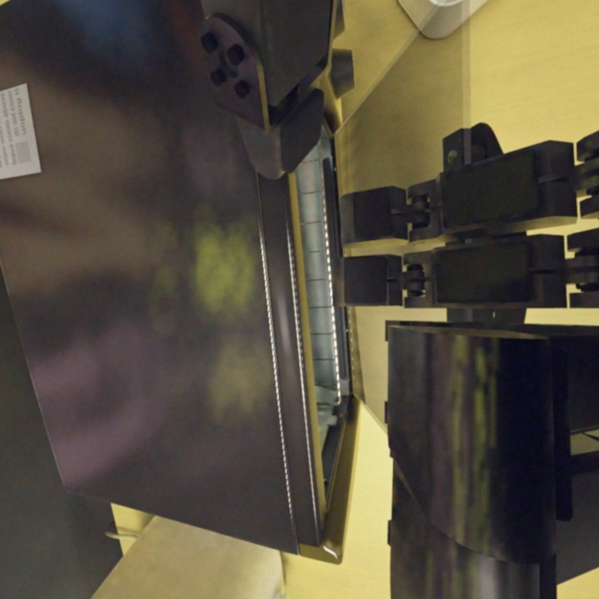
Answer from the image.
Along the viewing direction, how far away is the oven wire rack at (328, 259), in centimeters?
26.9 cm
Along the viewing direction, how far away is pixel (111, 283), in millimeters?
177 mm
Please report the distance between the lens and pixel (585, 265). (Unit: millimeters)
98 mm
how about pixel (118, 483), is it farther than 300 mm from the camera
no
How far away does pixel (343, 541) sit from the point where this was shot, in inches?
7.1 in
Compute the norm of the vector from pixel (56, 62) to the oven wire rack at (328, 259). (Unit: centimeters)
22.0 cm
